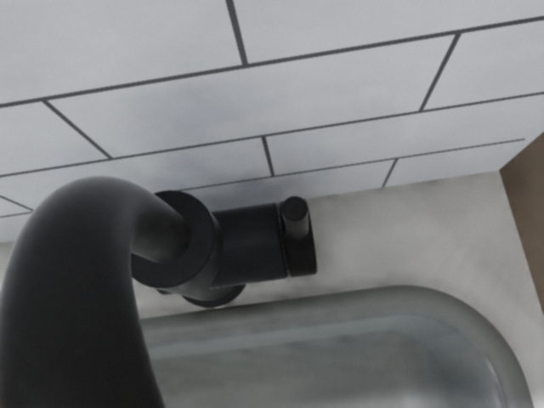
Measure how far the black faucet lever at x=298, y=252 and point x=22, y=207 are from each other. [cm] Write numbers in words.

Eleven centimetres.

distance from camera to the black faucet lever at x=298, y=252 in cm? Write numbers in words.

Fourteen centimetres.

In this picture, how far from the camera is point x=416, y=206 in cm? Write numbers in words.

Twenty centimetres.

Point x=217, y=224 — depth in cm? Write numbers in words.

Fourteen centimetres.

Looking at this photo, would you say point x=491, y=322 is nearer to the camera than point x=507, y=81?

No.

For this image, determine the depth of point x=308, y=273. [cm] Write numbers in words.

Fifteen centimetres.

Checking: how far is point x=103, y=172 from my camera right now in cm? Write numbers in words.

Fifteen centimetres.

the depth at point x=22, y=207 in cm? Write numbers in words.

Seventeen centimetres.

